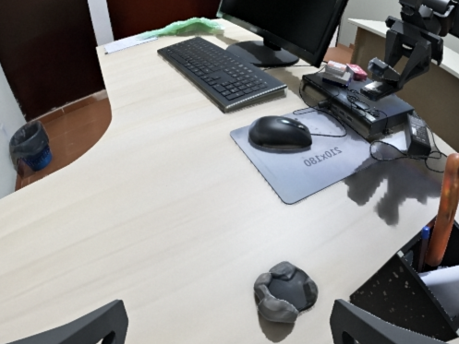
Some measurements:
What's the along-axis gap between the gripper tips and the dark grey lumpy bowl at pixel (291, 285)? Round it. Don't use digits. Five inches.
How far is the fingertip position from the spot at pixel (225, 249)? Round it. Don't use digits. Eight inches.
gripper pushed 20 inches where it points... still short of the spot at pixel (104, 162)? No.
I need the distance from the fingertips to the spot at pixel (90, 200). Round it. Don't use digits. Thirteen inches.
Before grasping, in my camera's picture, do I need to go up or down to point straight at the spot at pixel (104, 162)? Up.
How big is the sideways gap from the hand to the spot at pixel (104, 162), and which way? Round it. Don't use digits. Left eight inches.
